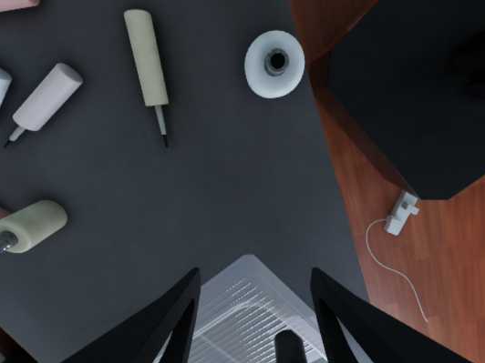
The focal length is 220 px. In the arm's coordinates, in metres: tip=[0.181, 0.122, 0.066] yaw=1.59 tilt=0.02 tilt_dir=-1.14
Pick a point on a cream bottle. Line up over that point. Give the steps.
Cream bottle: at (21, 236)
Where the gripper would land: (254, 210)
Gap right in the image: about -0.174 m
Gap up in the image: about -0.005 m
Image right, in the arm's axes = (cos(yaw), sin(yaw)) = (cos(1.59), sin(1.59)) = (-0.019, 1.000)
Image up, in the arm's axes = (-sin(yaw), cos(yaw)) = (-1.000, -0.019)
Move = gap right * image right + gap up * image up = -0.174 * (-0.019, 1.000) + (-0.005) * (-1.000, -0.019) = (0.008, -0.174) m
Goal = tip + move = (0.181, 0.122) + (0.008, -0.174) = (0.189, -0.052) m
Length of the move = sqrt(0.008^2 + (-0.174)^2) = 0.174 m
Lined up to begin with (within 0.02 m)? 0.174 >= 0.02, so no
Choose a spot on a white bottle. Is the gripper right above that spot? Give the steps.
White bottle: at (272, 73)
Where the gripper would land: (254, 210)
Gap right in the image: about 0.007 m
Gap up in the image: about 0.105 m
Image right, in the arm's axes = (cos(yaw), sin(yaw)) = (cos(1.59), sin(1.59)) = (-0.019, 1.000)
Image up, in the arm's axes = (-sin(yaw), cos(yaw)) = (-1.000, -0.019)
Move = gap right * image right + gap up * image up = 0.007 * (-0.019, 1.000) + 0.105 * (-1.000, -0.019) = (-0.105, 0.005) m
Goal = tip + move = (0.181, 0.122) + (-0.105, 0.005) = (0.076, 0.127) m
Length of the move = sqrt((-0.105)^2 + 0.005^2) = 0.105 m
Lined up (within 0.02 m)? 0.105 >= 0.02, so no
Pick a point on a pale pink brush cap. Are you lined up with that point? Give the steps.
Pale pink brush cap: at (46, 103)
Where the gripper would land: (254, 210)
Gap right in the image: about -0.146 m
Gap up in the image: about 0.089 m
Image right, in the arm's axes = (cos(yaw), sin(yaw)) = (cos(1.59), sin(1.59)) = (-0.019, 1.000)
Image up, in the arm's axes = (-sin(yaw), cos(yaw)) = (-1.000, -0.019)
Move = gap right * image right + gap up * image up = -0.146 * (-0.019, 1.000) + 0.089 * (-1.000, -0.019) = (-0.086, -0.148) m
Goal = tip + move = (0.181, 0.122) + (-0.086, -0.148) = (0.095, -0.026) m
Length of the move = sqrt((-0.086)^2 + (-0.148)^2) = 0.171 m
Lined up (within 0.02 m)? 0.171 >= 0.02, so no
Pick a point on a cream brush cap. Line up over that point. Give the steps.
Cream brush cap: at (144, 55)
Where the gripper would land: (254, 210)
Gap right in the image: about -0.072 m
Gap up in the image: about 0.118 m
Image right, in the arm's axes = (cos(yaw), sin(yaw)) = (cos(1.59), sin(1.59)) = (-0.019, 1.000)
Image up, in the arm's axes = (-sin(yaw), cos(yaw)) = (-1.000, -0.019)
Move = gap right * image right + gap up * image up = -0.072 * (-0.019, 1.000) + 0.118 * (-1.000, -0.019) = (-0.117, -0.074) m
Goal = tip + move = (0.181, 0.122) + (-0.117, -0.074) = (0.064, 0.048) m
Length of the move = sqrt((-0.117)^2 + (-0.074)^2) = 0.138 m
Lined up to begin with (within 0.02 m)? 0.138 >= 0.02, so no
